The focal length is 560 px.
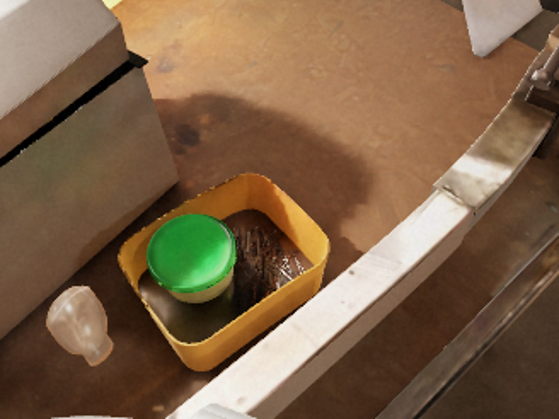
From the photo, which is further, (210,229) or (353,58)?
(353,58)

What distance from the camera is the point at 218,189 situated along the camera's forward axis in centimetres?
64.6

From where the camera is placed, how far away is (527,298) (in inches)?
23.85

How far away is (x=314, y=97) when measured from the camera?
32.38 inches

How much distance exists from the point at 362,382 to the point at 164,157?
0.351 m

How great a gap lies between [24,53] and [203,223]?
234 millimetres

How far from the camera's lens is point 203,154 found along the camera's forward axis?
0.768 m

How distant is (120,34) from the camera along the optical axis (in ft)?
1.819

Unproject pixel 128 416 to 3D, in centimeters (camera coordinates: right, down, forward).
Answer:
(-15.2, 20.9, 55.7)

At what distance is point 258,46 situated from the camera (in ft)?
2.952

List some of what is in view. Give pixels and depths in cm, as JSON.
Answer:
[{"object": "yellow nail container", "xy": [215, 322], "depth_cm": 59.7}, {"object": "small translucent container", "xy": [82, 312], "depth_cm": 57.5}]

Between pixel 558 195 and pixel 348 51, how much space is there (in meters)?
0.377

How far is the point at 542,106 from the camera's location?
2.196 feet

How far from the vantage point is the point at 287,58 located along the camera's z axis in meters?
0.878

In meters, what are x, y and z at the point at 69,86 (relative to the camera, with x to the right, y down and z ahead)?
(-0.196, -0.114, 0.533)

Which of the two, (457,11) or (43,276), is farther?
(457,11)

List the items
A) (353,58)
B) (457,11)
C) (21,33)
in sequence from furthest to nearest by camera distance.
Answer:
(457,11) > (353,58) > (21,33)

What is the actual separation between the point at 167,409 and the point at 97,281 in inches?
7.14
